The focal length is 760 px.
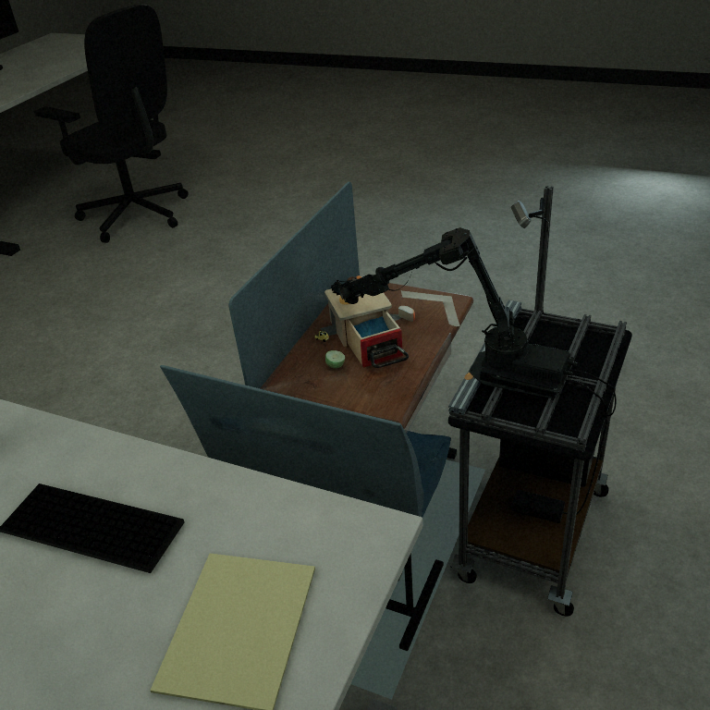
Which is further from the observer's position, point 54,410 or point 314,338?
point 54,410

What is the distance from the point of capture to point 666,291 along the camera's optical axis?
3.337 m

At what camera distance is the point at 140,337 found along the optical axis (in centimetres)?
336.3

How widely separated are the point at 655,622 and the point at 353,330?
1.145 m

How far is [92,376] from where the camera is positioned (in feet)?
10.376

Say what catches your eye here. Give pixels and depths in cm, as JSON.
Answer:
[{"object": "computer keyboard", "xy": [52, 507], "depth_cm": 157.9}, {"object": "wooden drawer", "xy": [387, 349], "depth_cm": 197.7}]

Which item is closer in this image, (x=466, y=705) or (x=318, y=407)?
(x=318, y=407)

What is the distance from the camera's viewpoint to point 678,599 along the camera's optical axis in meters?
2.131

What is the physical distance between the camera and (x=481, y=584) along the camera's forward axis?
2.219 meters

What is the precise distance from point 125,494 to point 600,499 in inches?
59.76

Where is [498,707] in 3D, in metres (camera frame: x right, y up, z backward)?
(0.362, -0.888, -1.926)

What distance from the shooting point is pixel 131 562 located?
4.786ft

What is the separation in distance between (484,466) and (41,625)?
1.579 meters

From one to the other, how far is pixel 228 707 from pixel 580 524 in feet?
4.118

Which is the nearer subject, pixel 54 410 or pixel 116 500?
pixel 116 500

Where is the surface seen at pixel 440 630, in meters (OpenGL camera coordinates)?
(0.236, -0.761, -2.110)

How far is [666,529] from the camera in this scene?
2325 mm

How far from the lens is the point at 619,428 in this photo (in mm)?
2686
